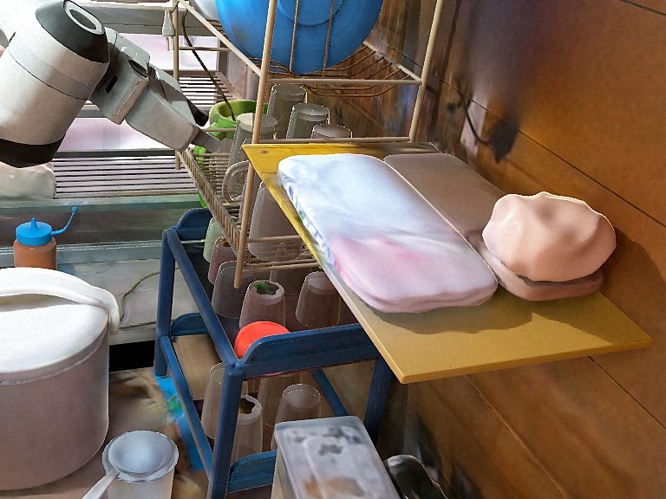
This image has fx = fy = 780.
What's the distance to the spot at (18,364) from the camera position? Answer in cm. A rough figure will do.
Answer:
101 centimeters
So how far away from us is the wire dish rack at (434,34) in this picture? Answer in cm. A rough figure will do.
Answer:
91 centimeters
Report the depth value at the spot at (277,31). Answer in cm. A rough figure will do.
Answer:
93 centimeters
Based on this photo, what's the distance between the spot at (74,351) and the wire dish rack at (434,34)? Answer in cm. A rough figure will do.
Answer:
62 centimeters
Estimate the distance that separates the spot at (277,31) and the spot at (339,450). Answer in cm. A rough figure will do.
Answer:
52 centimeters
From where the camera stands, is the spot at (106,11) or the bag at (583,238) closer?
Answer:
the bag at (583,238)
